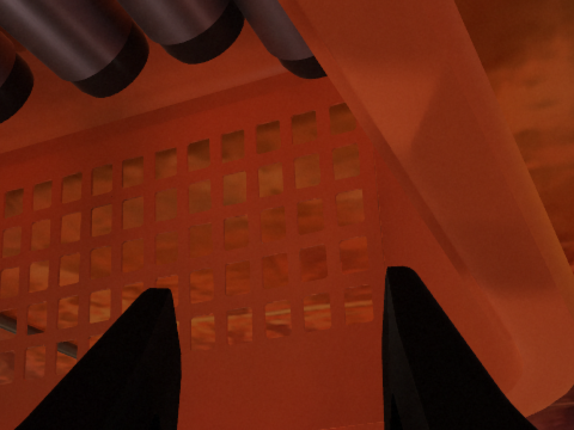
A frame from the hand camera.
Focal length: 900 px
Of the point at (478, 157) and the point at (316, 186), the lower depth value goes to the point at (478, 157).
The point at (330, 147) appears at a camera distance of 22.4 centimetres.
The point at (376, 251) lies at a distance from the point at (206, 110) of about 6.7 centimetres.
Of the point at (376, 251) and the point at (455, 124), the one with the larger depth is the point at (376, 251).
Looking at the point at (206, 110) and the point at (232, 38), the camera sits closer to the point at (232, 38).
